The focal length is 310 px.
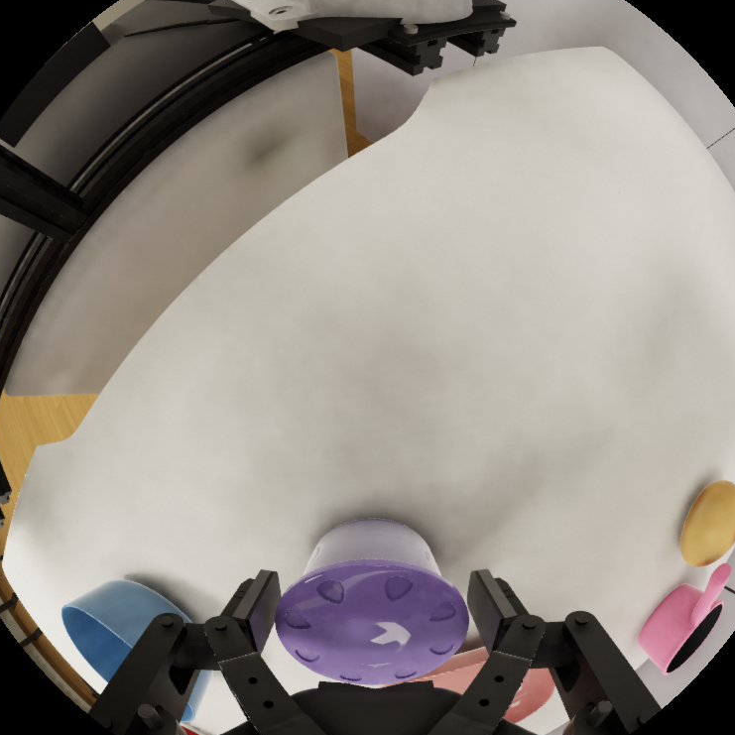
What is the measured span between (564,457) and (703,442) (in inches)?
6.55

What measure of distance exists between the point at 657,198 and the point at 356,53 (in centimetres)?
88.7

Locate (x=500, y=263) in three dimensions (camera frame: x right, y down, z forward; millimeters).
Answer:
(70, -55, 145)

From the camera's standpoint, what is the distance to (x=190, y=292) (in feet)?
0.484

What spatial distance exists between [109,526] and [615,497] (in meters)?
0.340

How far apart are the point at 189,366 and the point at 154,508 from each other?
0.305 ft

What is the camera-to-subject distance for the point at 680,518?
0.135 m

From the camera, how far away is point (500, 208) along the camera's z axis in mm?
147

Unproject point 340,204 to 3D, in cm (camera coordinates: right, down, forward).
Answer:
(-1.4, -8.6, 14.8)

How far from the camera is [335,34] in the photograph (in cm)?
10.0

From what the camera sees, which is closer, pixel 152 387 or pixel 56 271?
pixel 152 387

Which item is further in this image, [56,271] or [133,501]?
[56,271]

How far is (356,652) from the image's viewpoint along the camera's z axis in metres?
0.083

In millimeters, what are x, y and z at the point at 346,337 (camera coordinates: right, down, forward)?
(-10, -14, 145)

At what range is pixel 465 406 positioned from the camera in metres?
0.142

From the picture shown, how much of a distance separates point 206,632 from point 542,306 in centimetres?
20.3

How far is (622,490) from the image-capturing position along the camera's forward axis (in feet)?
0.453

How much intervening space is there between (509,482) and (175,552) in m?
0.201

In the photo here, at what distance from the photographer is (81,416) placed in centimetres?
90.7

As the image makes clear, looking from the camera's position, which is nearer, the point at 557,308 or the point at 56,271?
the point at 557,308

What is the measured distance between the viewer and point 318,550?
0.122m
